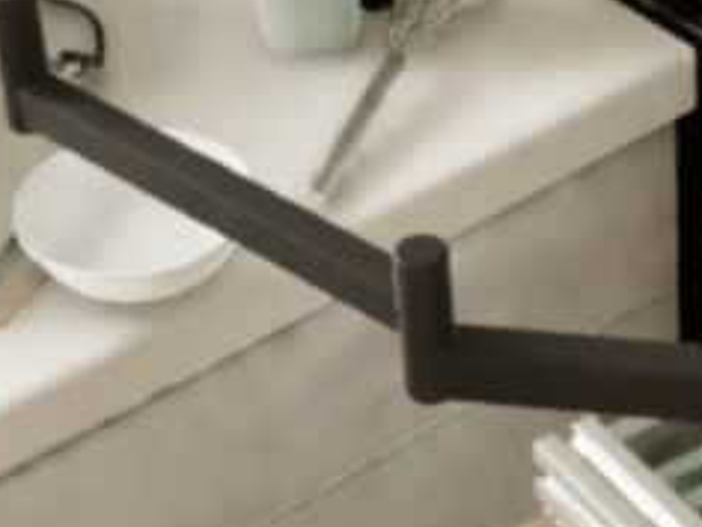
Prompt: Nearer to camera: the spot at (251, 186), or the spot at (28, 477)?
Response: the spot at (251, 186)

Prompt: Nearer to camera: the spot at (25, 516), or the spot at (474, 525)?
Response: the spot at (25, 516)

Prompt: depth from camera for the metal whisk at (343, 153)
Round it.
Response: roughly 6 ft

